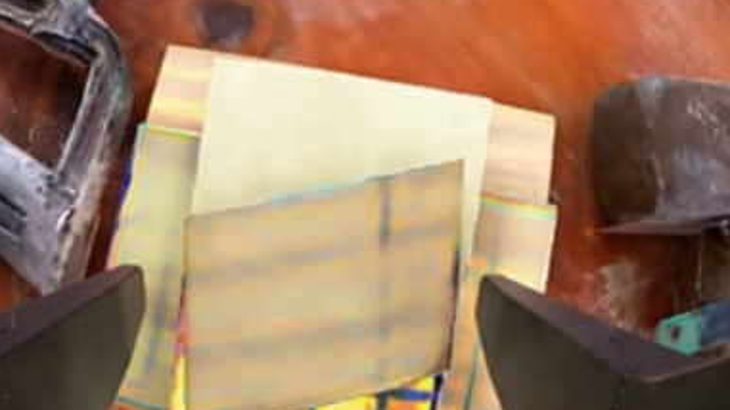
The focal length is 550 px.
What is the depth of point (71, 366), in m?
0.077
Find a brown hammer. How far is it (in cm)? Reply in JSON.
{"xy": [702, 150], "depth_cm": 13.0}
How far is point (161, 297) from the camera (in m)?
0.129
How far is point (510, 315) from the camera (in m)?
0.091
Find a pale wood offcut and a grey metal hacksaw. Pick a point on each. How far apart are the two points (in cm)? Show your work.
Pale wood offcut: pixel (273, 324), depth ≈ 10.5 cm
Grey metal hacksaw: pixel (8, 196), depth ≈ 14.5 cm
Difference in the image plane ≈ 8.4 cm
Depth difference = 14.5 - 10.5 = 4.0 cm
Total distance = √(difference in the image plane² + depth difference²) = √(8.4² + 4.0²) = 9.3 cm
